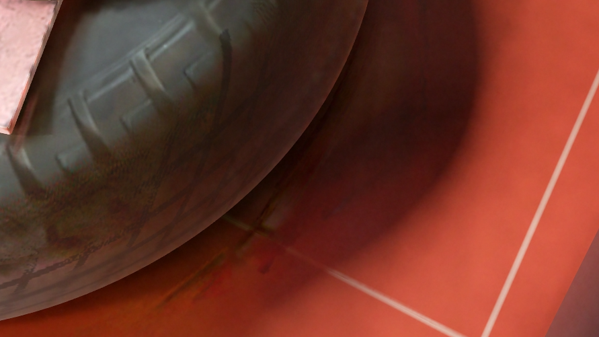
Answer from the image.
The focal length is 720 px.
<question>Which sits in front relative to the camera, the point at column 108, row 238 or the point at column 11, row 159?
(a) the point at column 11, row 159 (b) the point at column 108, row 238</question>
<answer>(a) the point at column 11, row 159</answer>
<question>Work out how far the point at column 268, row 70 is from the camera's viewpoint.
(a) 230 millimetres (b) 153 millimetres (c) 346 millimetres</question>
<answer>(c) 346 millimetres</answer>
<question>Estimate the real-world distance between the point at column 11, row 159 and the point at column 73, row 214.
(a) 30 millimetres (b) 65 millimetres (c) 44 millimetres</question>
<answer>(c) 44 millimetres</answer>
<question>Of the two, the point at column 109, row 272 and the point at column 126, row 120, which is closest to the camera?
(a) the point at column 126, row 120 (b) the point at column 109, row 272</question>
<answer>(a) the point at column 126, row 120</answer>
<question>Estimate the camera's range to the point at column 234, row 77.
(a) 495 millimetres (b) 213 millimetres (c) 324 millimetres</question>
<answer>(c) 324 millimetres</answer>
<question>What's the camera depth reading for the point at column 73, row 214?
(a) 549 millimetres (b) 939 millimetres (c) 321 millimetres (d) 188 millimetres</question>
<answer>(c) 321 millimetres</answer>
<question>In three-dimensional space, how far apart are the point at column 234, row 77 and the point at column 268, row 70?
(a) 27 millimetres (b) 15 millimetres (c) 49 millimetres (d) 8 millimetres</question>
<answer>(a) 27 millimetres</answer>
